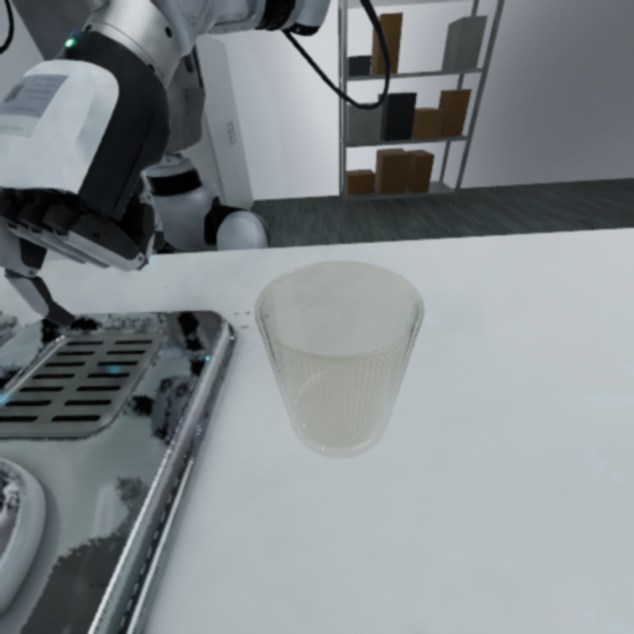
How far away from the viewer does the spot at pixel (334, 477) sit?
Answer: around 18.1 cm
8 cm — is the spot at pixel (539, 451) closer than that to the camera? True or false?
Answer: false
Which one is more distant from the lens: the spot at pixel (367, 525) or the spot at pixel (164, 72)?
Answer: the spot at pixel (164, 72)
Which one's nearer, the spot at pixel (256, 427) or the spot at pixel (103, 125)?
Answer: the spot at pixel (103, 125)
